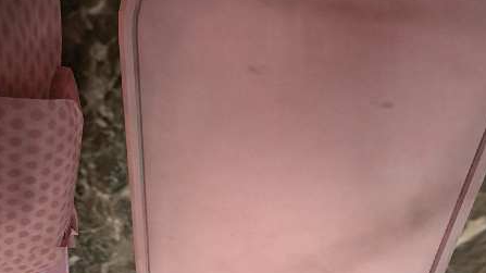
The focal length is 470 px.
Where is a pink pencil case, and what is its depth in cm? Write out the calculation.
Position in the image: (303, 251)
Edges: (129, 183), (481, 183)
Span in pixels = 481 - 129 = 352 px
Actual span: about 8.9 cm
Depth = focal length * actual span / span in pixels = 470 * 8.9 / 352 = 11.9 cm
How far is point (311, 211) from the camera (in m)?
0.12
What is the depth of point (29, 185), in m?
0.12
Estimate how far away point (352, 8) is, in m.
0.09
